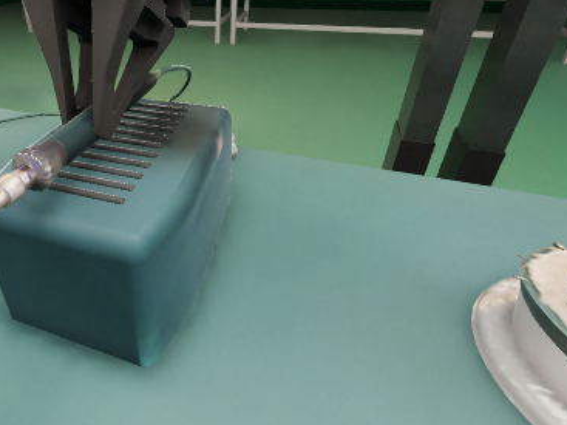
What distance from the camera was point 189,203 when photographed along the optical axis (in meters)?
0.182

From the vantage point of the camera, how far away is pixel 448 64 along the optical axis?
0.619m

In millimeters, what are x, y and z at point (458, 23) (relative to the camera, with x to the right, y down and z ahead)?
(232, -282, 580)

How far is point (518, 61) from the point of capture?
24.08 inches

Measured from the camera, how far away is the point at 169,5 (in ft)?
0.573

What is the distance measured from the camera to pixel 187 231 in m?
0.189

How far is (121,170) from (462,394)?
0.670 ft

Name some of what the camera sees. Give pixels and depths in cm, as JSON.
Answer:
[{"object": "soldering iron", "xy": [30, 176], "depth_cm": 12.8}]

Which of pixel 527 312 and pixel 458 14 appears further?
pixel 458 14

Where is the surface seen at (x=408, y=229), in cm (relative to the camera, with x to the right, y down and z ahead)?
(8.2, 0.5, 33.0)

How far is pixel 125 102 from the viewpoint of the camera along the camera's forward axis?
18.0 cm

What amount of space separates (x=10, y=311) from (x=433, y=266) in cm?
27.9

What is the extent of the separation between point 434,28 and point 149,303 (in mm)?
600

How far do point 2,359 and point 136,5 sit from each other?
206 millimetres

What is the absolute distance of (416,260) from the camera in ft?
1.004

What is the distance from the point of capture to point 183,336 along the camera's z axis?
0.222m
